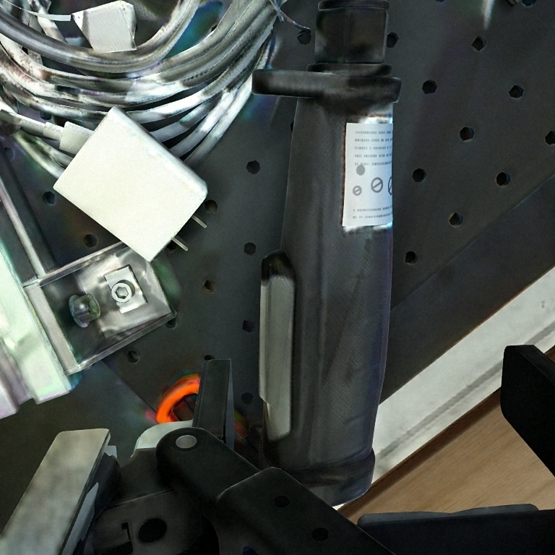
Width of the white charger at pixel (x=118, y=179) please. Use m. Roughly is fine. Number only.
0.05

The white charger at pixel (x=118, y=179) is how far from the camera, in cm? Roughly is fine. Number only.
21

